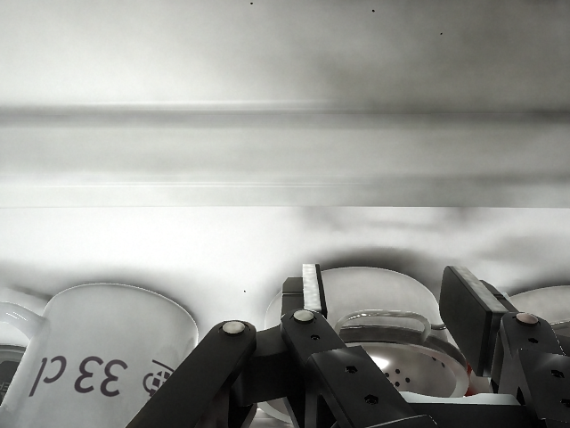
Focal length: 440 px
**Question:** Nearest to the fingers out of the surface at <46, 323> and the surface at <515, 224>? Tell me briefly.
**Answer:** That's the surface at <515, 224>.

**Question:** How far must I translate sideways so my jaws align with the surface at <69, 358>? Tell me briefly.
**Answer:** That's 127 millimetres left.

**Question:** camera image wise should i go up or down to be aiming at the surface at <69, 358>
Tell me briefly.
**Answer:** In the picture, down.

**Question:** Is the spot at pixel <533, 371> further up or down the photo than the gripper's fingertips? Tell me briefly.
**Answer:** In the photo, the spot at pixel <533, 371> appears further down.

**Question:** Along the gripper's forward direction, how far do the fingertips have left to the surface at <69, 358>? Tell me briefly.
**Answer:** That'd be 8 millimetres.

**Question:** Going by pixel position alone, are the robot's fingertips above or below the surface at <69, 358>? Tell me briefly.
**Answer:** The robot's fingertips appear above the surface at <69, 358> in the image.

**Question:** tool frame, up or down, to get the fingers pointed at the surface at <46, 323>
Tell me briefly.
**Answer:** Move down.

